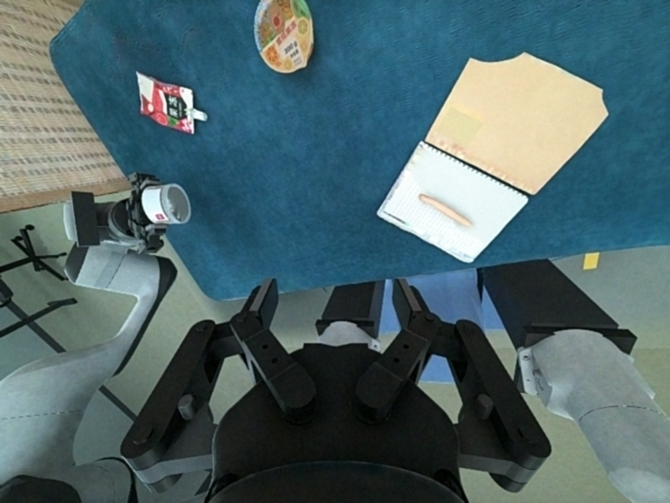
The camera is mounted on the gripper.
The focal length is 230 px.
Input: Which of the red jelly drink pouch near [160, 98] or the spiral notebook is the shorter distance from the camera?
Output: The spiral notebook
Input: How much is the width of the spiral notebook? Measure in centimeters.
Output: 20.7 centimetres
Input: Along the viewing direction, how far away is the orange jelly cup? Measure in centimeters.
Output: 33.6 centimetres
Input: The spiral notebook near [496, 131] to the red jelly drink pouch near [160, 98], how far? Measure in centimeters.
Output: 61.6 centimetres
